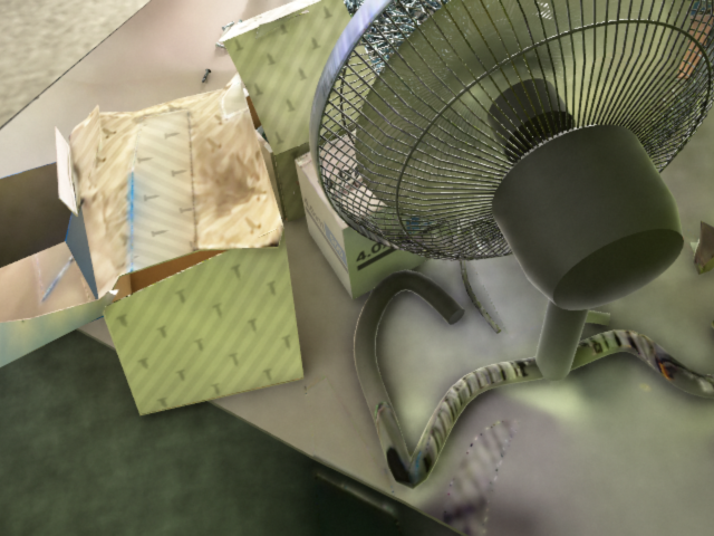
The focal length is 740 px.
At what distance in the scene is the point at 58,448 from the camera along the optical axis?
24.69 inches

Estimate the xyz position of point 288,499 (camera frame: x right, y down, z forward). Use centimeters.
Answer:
(-5.4, 18.3, 58.7)

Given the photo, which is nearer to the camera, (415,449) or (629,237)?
(629,237)

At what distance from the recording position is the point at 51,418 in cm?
64.4

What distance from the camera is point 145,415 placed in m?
0.639

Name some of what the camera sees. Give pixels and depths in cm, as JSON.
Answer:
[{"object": "pale green box", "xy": [216, 284], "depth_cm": 57.6}, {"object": "desk fan", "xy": [501, 142], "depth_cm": 51.3}, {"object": "small brown scrap", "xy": [703, 250], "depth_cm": 66.8}, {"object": "thin curved cord", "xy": [475, 300], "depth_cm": 66.9}]

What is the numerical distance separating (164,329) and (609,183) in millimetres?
347

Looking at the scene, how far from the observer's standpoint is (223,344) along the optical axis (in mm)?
606

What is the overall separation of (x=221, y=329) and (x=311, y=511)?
0.160 meters

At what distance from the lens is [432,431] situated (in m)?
0.583

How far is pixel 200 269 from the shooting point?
563mm

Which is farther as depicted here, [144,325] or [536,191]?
[144,325]

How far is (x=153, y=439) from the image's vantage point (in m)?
0.626

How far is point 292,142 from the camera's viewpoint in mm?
689

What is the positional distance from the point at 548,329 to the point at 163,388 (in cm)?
31.5

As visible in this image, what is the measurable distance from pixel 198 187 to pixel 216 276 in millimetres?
83

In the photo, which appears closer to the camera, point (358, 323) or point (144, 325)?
point (144, 325)

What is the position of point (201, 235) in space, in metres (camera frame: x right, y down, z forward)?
(-0.120, -0.025, 0.570)
